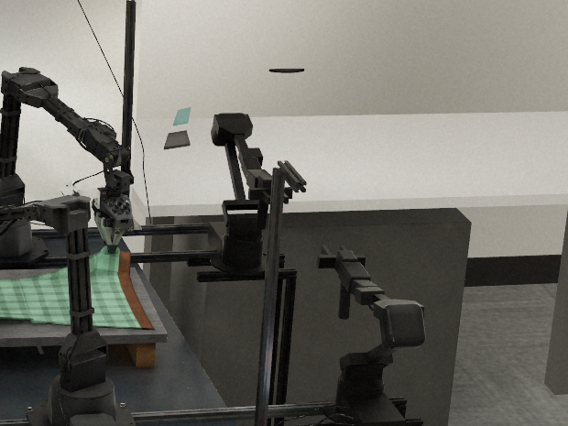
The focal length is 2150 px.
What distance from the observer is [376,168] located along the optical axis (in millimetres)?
5864

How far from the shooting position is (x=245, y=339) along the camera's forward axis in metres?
5.753

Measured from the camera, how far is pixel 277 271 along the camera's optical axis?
158.77 inches

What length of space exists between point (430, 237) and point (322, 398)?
53.1 cm

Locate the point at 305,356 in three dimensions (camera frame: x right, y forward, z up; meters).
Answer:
(0.058, 5.824, -0.389)

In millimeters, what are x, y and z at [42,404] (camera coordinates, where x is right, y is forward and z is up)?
(-477, 4235, -379)

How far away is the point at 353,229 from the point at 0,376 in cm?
154.2

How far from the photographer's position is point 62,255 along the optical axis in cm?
509.5

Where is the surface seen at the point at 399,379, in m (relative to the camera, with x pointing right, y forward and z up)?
(0.319, 5.934, -0.459)

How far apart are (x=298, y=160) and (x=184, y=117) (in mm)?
445

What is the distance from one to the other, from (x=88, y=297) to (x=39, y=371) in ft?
1.337

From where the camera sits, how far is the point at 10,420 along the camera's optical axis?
4.190m

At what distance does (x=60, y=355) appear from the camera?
13.488 feet

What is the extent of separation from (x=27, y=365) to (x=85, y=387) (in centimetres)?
37.1

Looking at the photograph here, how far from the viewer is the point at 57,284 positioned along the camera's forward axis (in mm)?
4684

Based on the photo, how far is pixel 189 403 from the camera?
14.358 feet

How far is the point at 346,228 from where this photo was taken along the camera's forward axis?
5.722 meters

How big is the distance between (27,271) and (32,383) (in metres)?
0.415
